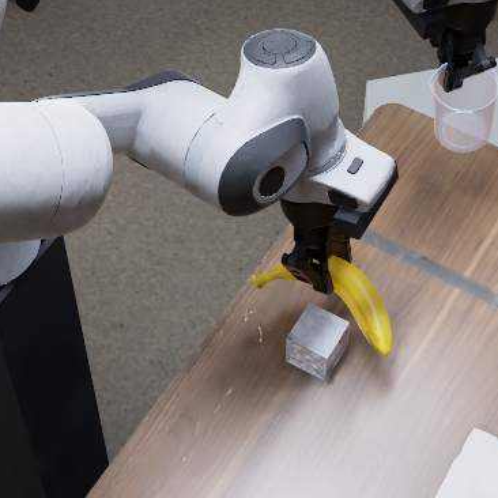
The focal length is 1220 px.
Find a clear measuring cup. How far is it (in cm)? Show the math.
Pixel: (459, 117)
Opposite edges: (434, 105), (493, 112)
Apparent span = sqrt((493 - 434)^2 + (112 - 105)^2) = 59 px
True span: about 6.8 cm
Distance from the camera = focal length * true span / apparent span = 1220 * 6.8 / 59 = 140.6 cm
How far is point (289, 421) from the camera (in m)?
1.337
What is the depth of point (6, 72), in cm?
292.0
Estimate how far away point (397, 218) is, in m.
1.518
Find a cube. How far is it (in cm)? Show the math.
Pixel: (327, 340)
Opposite edges: (303, 369), (331, 313)
Apparent span = sqrt((331 - 303)^2 + (369 - 313)^2) = 63 px
True span: about 7.3 cm
Distance from the camera = focal length * true span / apparent span = 1220 * 7.3 / 63 = 141.4 cm
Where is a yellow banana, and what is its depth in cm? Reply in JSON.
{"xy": [343, 282], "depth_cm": 134.8}
